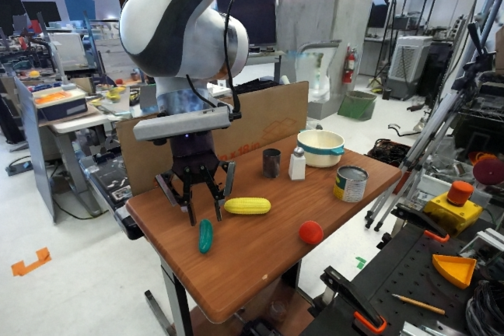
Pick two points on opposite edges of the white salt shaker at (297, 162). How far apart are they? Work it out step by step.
True span ≈ 8.2 cm
Edges: (296, 180), (298, 147)
Span in the image = √((298 − 296)² + (180 − 147)²) = 33 px
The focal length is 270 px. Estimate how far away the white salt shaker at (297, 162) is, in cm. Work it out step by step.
Distance from the camera = focal length × true span / span in the image = 270 × 8.2 / 33 = 67.1 cm
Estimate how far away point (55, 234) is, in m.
1.526
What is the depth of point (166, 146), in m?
0.607
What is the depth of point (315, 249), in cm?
144.7
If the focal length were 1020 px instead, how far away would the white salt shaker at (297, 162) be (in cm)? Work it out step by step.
Distance from the camera = focal length × true span / span in the image = 1020 × 8.2 / 33 = 253.5 cm
